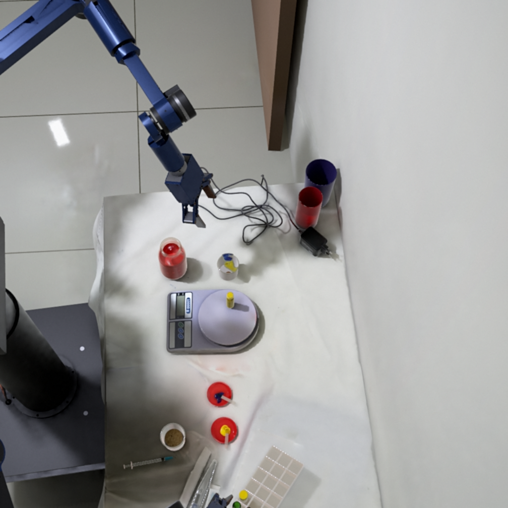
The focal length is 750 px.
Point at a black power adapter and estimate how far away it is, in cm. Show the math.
Location: (311, 237)
Endpoints: (302, 231), (331, 257)
Size in pixels = sqrt((331 - 302)^2 + (257 - 231)^2) = 39 px
Physical size ≈ 10.0 cm
Depth = focal length * physical size / size in pixels = 750 * 10.0 / 39 = 192.3 cm
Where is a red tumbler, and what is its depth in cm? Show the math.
Location: (313, 202)
Endpoints: (297, 205), (319, 210)
Size in pixels = sqrt((319 - 297)^2 + (210 - 205)^2) = 23 px
Physical size ≈ 5.9 cm
Depth = focal length * physical size / size in pixels = 750 * 5.9 / 23 = 192.4 cm
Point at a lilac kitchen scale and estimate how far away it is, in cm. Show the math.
Location: (208, 310)
Endpoints: (166, 321), (258, 320)
Size in pixels = sqrt((258 - 166)^2 + (321 - 320)^2) = 92 px
Physical size ≈ 23.0 cm
Depth = focal length * physical size / size in pixels = 750 * 23.0 / 92 = 187.5 cm
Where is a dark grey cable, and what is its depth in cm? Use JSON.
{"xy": [257, 206], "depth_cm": 197.8}
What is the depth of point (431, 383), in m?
1.244
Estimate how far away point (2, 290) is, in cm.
149.7
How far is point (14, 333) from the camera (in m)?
1.643
